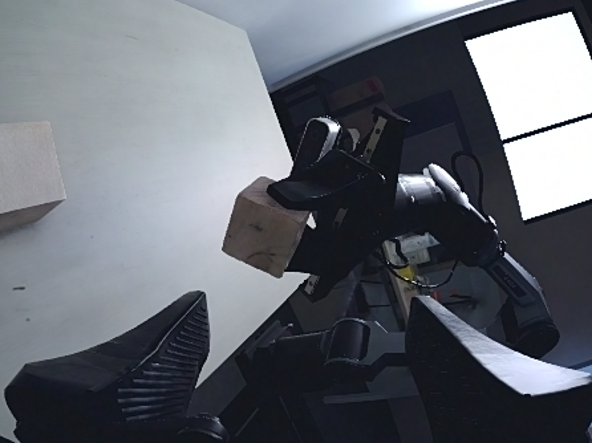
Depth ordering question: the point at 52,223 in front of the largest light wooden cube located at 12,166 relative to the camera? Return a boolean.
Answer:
false
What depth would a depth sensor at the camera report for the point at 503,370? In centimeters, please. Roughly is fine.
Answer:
Roughly 6 cm from the viewpoint.
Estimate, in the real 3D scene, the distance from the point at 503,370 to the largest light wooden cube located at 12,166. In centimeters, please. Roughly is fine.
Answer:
Somewhere around 34 cm.
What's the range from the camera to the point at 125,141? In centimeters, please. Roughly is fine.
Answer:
The point at 125,141 sits about 46 cm away.
